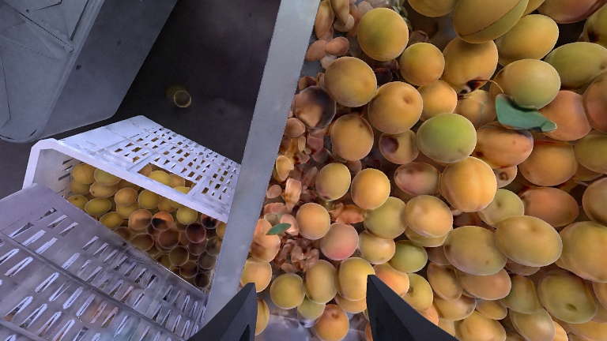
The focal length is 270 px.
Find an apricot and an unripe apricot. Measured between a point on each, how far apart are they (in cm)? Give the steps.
Apricot: at (391, 39), depth ≈ 19.4 cm
Unripe apricot: at (453, 133), depth ≈ 20.5 cm
Difference in the image plane ≈ 8.5 cm
Depth difference = 20.5 − 19.4 = 1.1 cm
Straight-line distance = √(difference in the image plane² + depth difference²) = √(8.5² + 1.1²) = 8.6 cm
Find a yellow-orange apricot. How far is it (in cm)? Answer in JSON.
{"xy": [418, 61], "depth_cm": 21.0}
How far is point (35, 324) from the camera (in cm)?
29.4
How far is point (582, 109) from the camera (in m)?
0.200
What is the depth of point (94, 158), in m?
0.402
